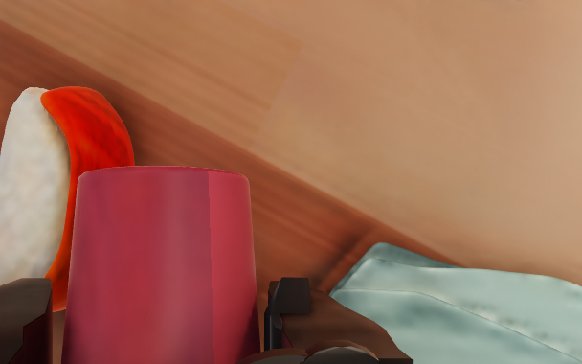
[INFO] camera range to the spot at (266, 8): 15.9cm
[INFO] distance camera to the spot at (371, 57): 15.7cm
[INFO] larger camera distance the spot at (246, 293) or the spot at (210, 34): the spot at (210, 34)
[INFO] 3D distance between the spot at (287, 11) and the spot at (371, 57): 2.3cm
[INFO] the spot at (21, 296) camera range: 11.5cm
[INFO] the spot at (394, 337) distance from lens: 15.4cm
